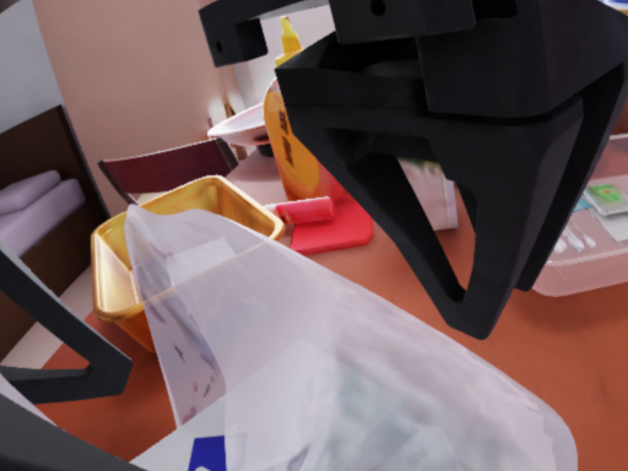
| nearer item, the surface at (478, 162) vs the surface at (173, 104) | The surface at (478, 162) |
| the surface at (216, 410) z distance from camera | 162mm |
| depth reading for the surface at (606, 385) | 167mm |
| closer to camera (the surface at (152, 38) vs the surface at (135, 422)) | The surface at (135, 422) |
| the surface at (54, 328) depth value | 127mm |
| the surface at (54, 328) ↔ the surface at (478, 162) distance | 136mm |
